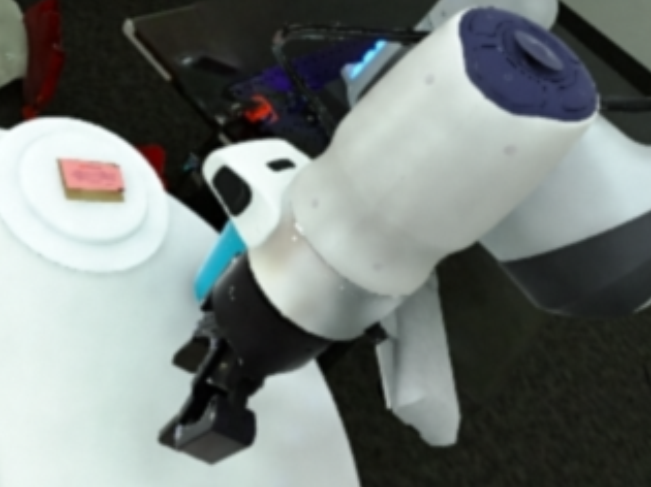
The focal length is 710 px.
(1) Can you estimate how far pixel (579, 176) is from the white plate at (104, 242) in centimeters? Reply in plain English.
Solution: The 3D distance between the white plate at (104, 242) and pixel (579, 176) comes to 40.5 cm.
(2) Can you estimate how far pixel (56, 65) is from pixel (240, 203) in centimeters? Reply in plain English.
Solution: The 3D distance between pixel (240, 203) and pixel (56, 65) comes to 125.8 cm.
(3) Can you estimate how far pixel (354, 213) is from pixel (550, 219) in centimeters? Reply in plain English.
Solution: The 3D distance between pixel (550, 219) and pixel (354, 213) comes to 10.9 cm.
(4) Can you estimate how far pixel (490, 331) is from pixel (430, 58) in centimeters? Reply in plain English.
Solution: The 3D distance between pixel (430, 58) and pixel (490, 331) comes to 64.0 cm.
